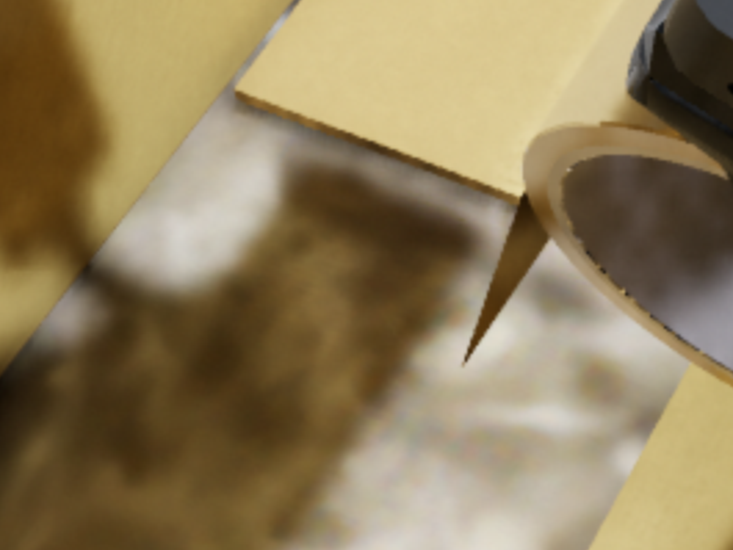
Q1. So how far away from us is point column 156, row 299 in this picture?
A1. 18.8 in

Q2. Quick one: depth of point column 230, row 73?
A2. 20.1 in

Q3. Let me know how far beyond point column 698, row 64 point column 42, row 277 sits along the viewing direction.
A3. 11.2 in

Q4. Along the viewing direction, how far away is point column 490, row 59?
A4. 19.5 in

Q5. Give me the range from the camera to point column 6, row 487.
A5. 17.9 in

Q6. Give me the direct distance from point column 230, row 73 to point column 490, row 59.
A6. 2.7 in

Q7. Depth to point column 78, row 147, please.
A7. 18.1 in

